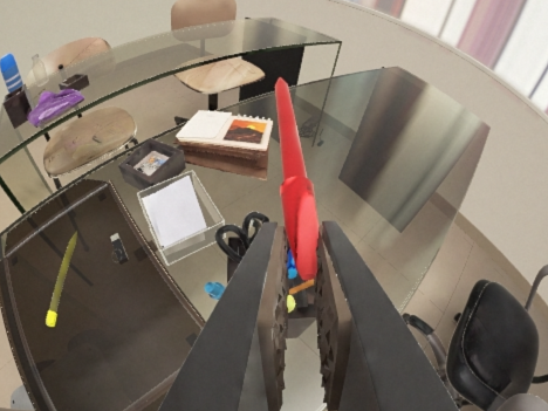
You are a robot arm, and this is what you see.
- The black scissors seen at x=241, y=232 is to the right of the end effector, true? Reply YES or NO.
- NO
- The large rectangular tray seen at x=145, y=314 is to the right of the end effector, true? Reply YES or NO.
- NO
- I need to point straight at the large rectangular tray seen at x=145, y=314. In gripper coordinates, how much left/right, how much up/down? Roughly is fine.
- Aligning the claw with the large rectangular tray seen at x=145, y=314 in the gripper's own frame takes 18 cm left and 15 cm down.
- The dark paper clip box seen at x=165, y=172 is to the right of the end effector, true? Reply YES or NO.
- NO
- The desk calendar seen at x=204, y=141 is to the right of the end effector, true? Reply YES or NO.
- NO
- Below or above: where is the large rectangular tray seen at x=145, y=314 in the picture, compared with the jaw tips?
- In the picture, the large rectangular tray seen at x=145, y=314 is below the jaw tips.
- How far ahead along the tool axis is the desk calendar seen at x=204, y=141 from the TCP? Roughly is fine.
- Depth-wise, along the approach, the desk calendar seen at x=204, y=141 lies in front of the fingers by 34 cm.
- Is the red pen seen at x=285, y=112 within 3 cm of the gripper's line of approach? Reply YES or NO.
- NO
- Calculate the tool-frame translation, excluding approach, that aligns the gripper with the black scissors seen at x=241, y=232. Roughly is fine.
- In the gripper frame, pointing the fingers straight at the black scissors seen at x=241, y=232 calls for a shift of 5 cm left and 4 cm down.
